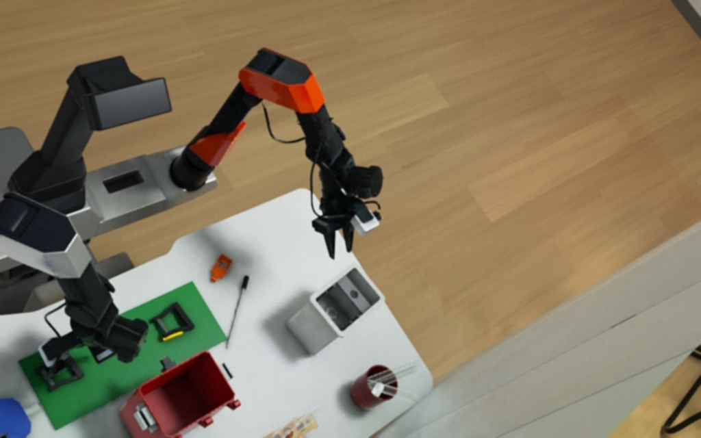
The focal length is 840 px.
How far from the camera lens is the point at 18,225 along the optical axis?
126.0 centimetres

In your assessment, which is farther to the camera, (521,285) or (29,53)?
(521,285)

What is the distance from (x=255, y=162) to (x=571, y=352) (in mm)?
2032

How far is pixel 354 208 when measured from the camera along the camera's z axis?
168.4 centimetres

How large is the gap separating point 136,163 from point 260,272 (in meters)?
0.377

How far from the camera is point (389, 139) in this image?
3.421 m

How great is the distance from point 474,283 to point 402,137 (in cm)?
67.4

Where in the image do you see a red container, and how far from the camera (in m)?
(165, 401), 1.675 m

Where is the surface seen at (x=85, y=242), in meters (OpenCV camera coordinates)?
(-0.593, 0.053, 1.887)

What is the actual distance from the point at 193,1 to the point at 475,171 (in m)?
1.346

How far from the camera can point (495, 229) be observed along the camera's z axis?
3.470 meters

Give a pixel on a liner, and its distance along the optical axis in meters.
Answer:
(309,324), 1.837 meters

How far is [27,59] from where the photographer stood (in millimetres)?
2789

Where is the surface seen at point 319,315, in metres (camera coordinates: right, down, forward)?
(-0.066, 0.205, 1.793)

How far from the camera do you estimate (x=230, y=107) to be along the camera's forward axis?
1.676m

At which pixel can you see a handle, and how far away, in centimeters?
(182, 314), 176.4 centimeters

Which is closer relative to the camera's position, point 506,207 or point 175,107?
point 175,107

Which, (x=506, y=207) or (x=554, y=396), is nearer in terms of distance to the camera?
(x=554, y=396)

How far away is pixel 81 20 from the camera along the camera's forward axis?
2.967 meters

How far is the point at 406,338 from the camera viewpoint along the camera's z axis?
6.685 ft
